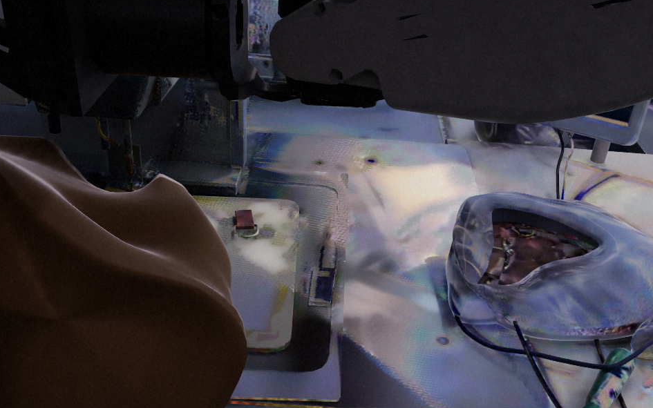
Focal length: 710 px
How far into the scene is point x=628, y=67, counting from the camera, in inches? 9.4 in
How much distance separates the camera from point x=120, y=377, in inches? 16.9 in
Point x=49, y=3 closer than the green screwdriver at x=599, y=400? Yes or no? yes
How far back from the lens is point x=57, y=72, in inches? 12.8 in
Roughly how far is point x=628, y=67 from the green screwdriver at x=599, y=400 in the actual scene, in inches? 12.9 in
